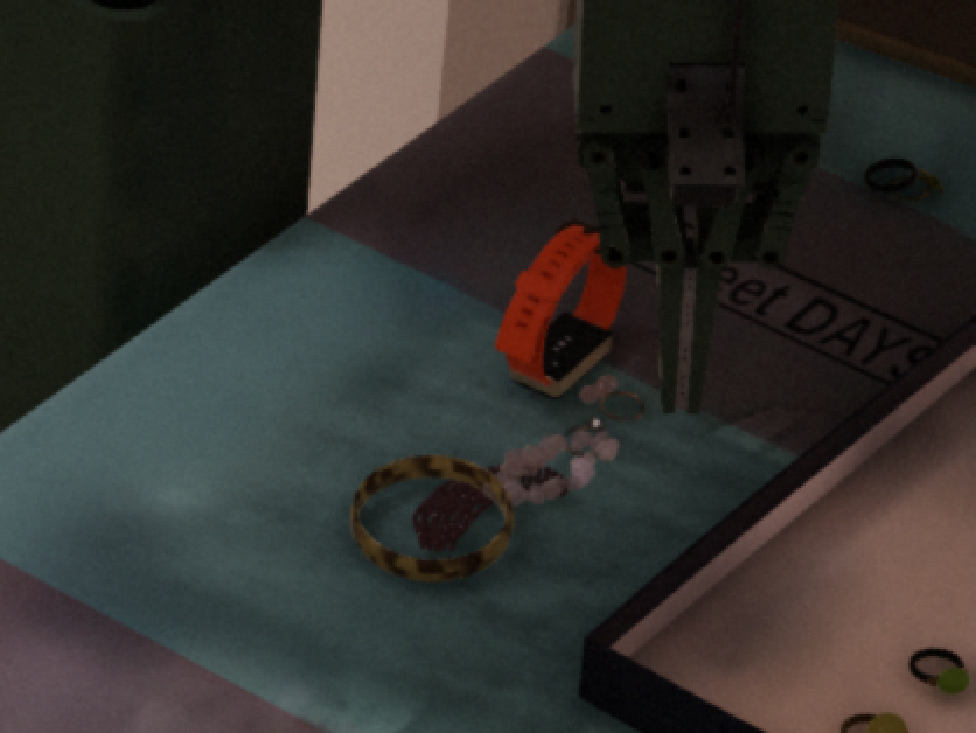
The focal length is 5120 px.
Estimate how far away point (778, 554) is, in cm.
198.9
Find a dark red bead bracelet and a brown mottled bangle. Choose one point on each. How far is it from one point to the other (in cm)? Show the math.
Dark red bead bracelet: pixel (442, 531), depth: about 198.8 cm
Brown mottled bangle: pixel (386, 556), depth: about 197.0 cm
Offset across the image: about 2.5 cm
Depth offset = 198.8 - 197.0 = 1.8 cm
Straight-line distance = sqrt(offset across the image^2 + depth offset^2) = sqrt(2.5^2 + 1.8^2) = 3.1 cm
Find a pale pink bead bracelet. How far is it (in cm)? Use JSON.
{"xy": [526, 463], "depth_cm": 201.5}
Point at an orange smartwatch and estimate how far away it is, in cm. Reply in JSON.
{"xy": [552, 362], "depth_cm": 206.6}
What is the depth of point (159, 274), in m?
2.157
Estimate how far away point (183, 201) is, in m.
2.147
